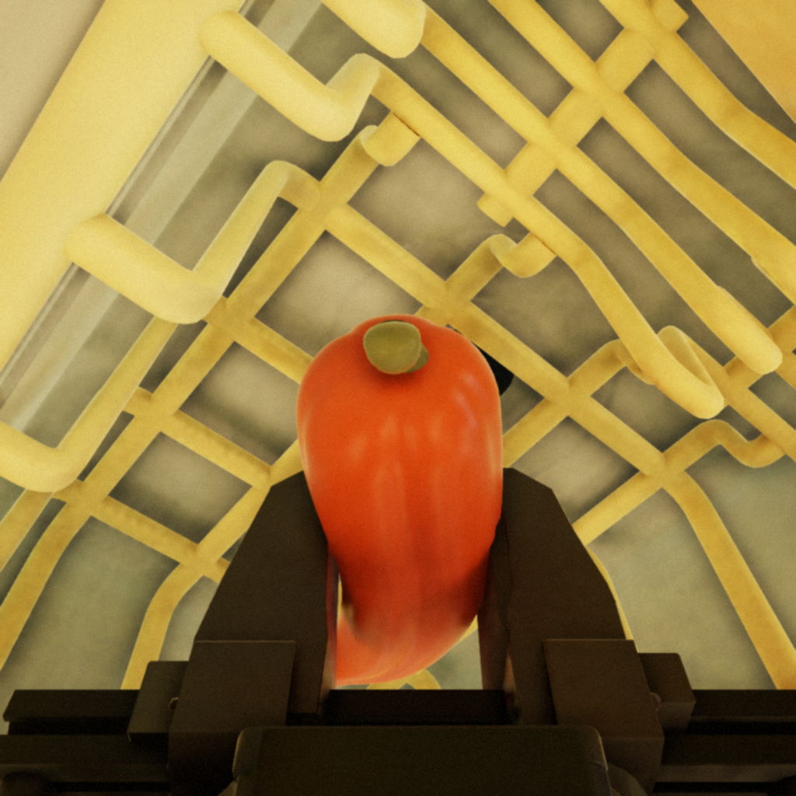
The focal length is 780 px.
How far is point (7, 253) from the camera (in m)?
0.065
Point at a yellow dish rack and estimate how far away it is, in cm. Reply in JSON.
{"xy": [78, 164], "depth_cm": 6.1}
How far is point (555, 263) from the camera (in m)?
0.132
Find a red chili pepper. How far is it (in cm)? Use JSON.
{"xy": [427, 434], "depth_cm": 9.1}
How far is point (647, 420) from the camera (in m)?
0.149
